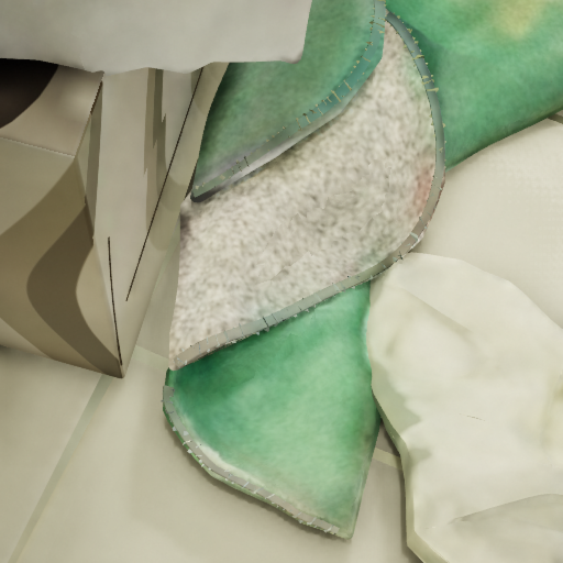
the spot at <162, 475> distance to camera (inches): 20.7
3D distance between the spot at <407, 353> and the spot at <162, 475> (inches): 2.9
the spot at <92, 183> depth (inches): 17.3
